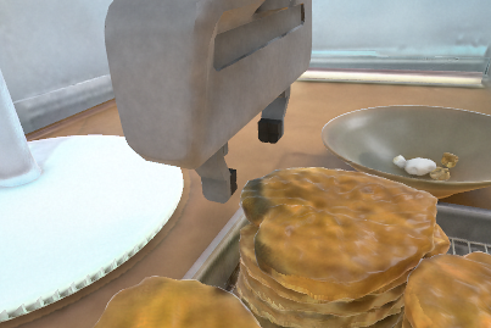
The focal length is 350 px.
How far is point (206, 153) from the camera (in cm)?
16.2
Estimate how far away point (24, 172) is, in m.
0.410
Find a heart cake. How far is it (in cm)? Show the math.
Position in the image: (322, 227)
Edges: (258, 229), (433, 241)
Size in pixels = √((433 - 258)² + (241 - 229)²) = 175 px
True size ≈ 9.9 cm
Depth = focal length × true size / size in pixels = 350 × 9.9 / 175 = 19.8 cm
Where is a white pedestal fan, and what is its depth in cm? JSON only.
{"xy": [10, 260], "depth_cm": 30.8}
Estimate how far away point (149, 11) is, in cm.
13.8
